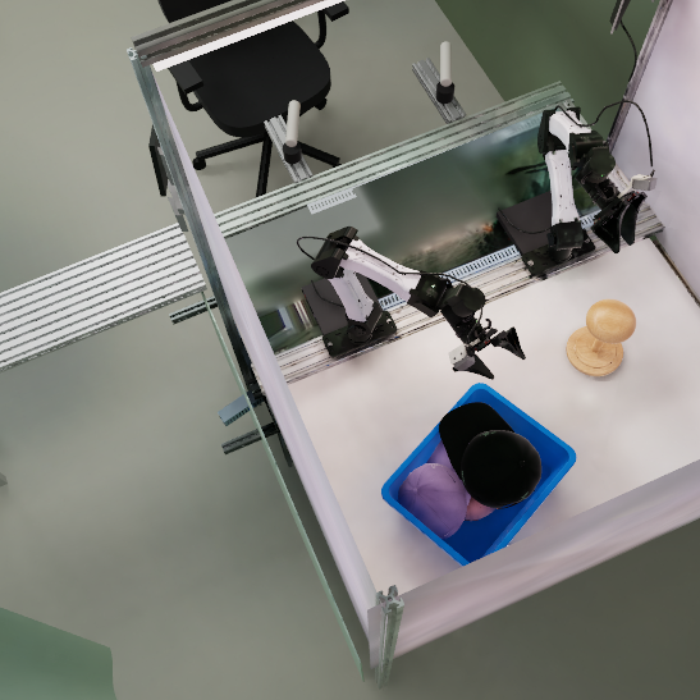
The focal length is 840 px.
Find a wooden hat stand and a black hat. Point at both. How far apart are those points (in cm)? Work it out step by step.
Wooden hat stand: at (607, 353), depth ≈ 223.2 cm
Black hat: at (506, 474), depth ≈ 193.2 cm
Gap in the image plane ≈ 44.5 cm
Depth gap = 223.2 − 193.2 = 30.0 cm
Distance = √(gap in the image plane² + depth gap²) = √(44.5² + 30.0²) = 53.7 cm
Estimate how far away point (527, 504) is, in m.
2.05
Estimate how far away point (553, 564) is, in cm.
164.6
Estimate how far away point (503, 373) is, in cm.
225.5
